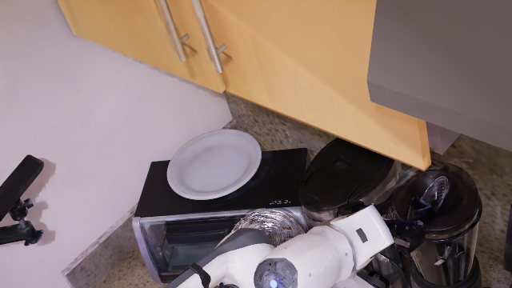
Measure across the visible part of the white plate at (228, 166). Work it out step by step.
Real size: about 22.1 cm
Edges: (167, 179), (260, 148)
Apparent size = sqrt((260 - 167)^2 + (179 - 148)^2) = 98 px
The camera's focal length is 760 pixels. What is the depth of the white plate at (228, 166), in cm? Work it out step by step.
Distance from the camera = focal length * real size / apparent size = 760 * 22.1 / 98 = 171.4 cm
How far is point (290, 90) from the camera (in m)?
1.17
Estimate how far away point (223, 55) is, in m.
1.24
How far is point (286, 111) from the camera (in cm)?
121.4
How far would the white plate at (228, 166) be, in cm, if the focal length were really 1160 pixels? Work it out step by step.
Distance from the camera = focal length * real size / apparent size = 1160 * 22.1 / 98 = 261.6 cm
